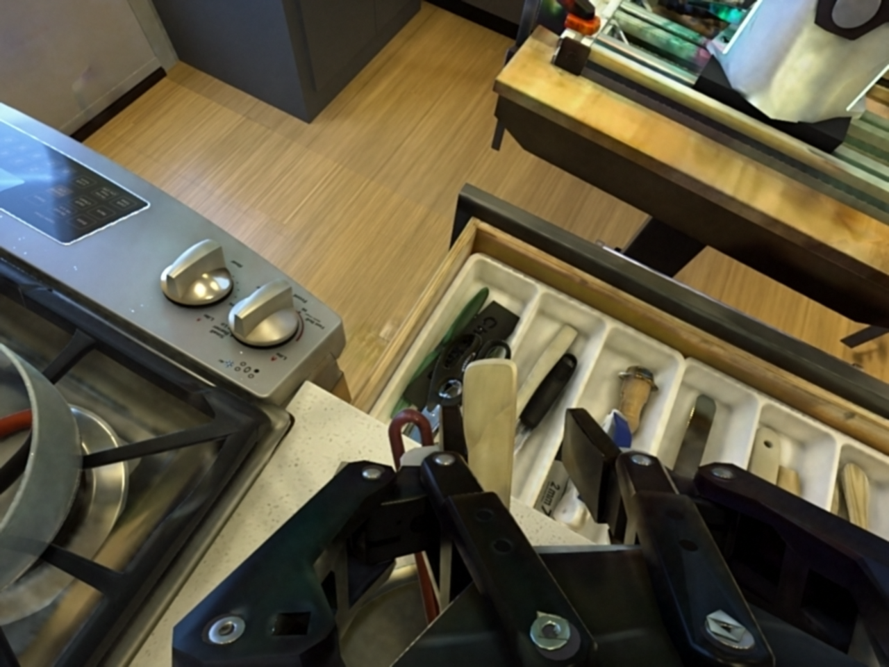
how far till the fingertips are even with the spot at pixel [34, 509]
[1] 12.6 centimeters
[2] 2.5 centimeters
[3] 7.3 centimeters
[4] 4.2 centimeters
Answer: 3
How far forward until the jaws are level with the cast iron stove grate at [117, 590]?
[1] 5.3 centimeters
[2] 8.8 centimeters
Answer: 2
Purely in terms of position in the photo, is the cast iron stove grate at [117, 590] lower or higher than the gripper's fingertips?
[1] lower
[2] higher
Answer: 1
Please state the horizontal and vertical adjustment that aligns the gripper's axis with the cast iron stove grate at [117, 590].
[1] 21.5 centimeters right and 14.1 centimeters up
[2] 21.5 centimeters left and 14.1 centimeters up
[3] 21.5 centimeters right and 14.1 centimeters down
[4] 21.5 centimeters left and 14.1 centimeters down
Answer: 4
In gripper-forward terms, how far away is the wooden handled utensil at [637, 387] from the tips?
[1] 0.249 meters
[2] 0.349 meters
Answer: 2
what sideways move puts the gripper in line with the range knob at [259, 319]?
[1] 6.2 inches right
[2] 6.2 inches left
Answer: 2
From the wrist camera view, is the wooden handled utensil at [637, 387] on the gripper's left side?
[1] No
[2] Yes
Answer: 1
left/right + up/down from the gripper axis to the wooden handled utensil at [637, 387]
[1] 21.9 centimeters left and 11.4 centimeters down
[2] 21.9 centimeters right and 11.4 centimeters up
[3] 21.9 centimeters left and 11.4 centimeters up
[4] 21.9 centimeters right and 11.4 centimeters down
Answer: 4
